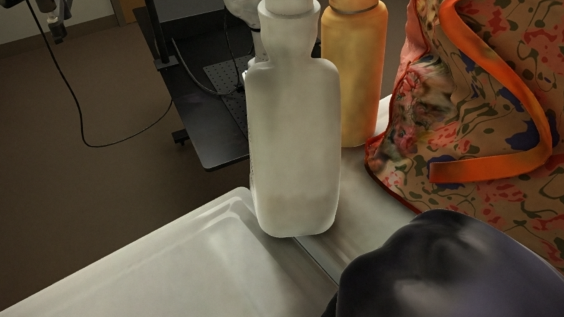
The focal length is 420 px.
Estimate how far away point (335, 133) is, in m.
0.41
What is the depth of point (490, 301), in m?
0.28
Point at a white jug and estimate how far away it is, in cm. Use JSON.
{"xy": [299, 165], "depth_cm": 41.3}
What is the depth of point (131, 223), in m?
1.94
